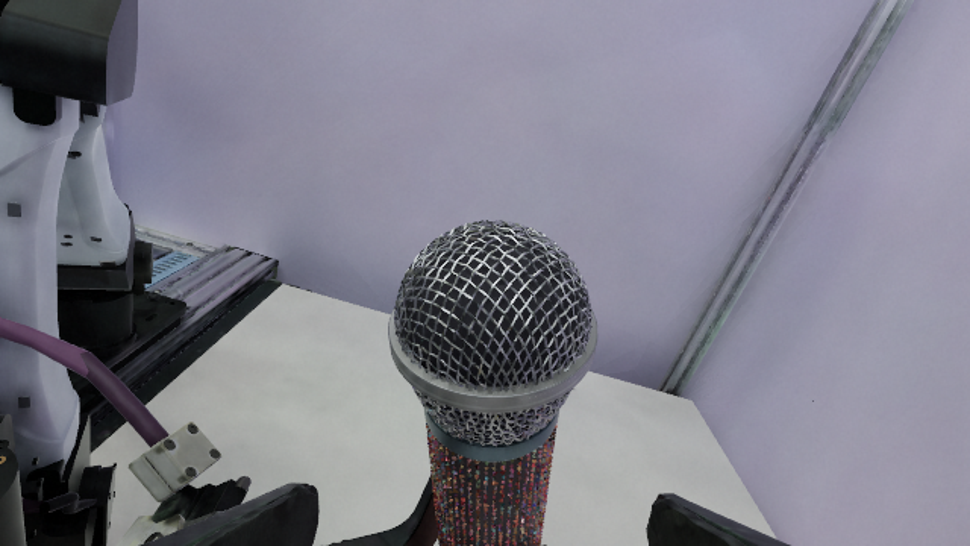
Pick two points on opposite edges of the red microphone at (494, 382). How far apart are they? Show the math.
Real size ≈ 3.7 cm
Edges: (409, 382), (578, 382)
Size in the image = 578 − 409 = 169 px
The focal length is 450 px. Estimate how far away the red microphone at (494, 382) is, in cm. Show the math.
Depth = focal length × real size ÷ size in the image = 450 × 3.7 ÷ 169 = 9.9 cm
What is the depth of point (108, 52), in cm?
17.4
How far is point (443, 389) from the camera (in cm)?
9.4
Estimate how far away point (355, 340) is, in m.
0.63
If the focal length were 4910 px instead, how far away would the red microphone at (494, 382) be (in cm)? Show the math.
Depth = focal length × real size ÷ size in the image = 4910 × 3.7 ÷ 169 = 107.5 cm
